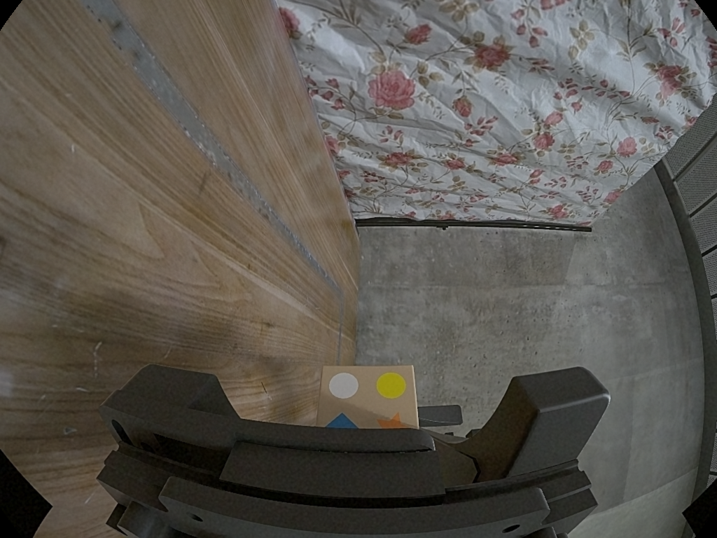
- For this image, determine the depth of point (455, 49). Use inches.
- 13.7 in
- I want to know how far point (271, 59) is from the camera. Use inches.
- 11.6 in
- From this vantage point, how far off is point (206, 73)? Use inches.
- 7.3 in
- Point (202, 112) further away than point (490, 218)?
- no
- Can you measure point (202, 112) to point (490, 218)? Use inches.
- 34.0 in
- the depth at point (621, 415)? Use inches.
- 25.9 in
- Is point (533, 276) nearer than 86 in to the camera or not?
- yes
